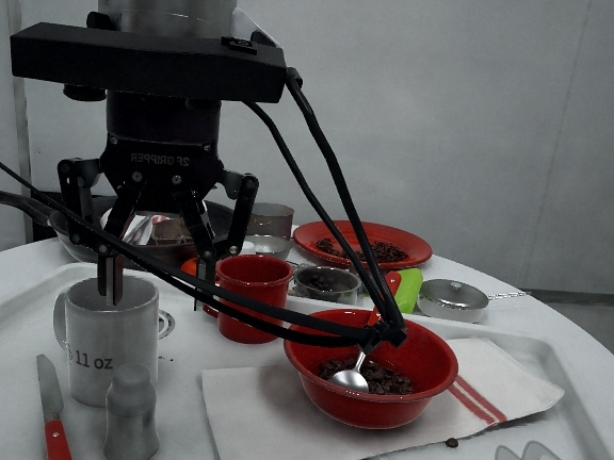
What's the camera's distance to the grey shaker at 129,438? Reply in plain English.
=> The camera is 38.4 centimeters from the grey shaker at 129,438.
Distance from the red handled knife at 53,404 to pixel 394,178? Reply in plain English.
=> Approximately 90.2 centimeters.
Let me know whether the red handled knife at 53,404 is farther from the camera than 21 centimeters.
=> yep
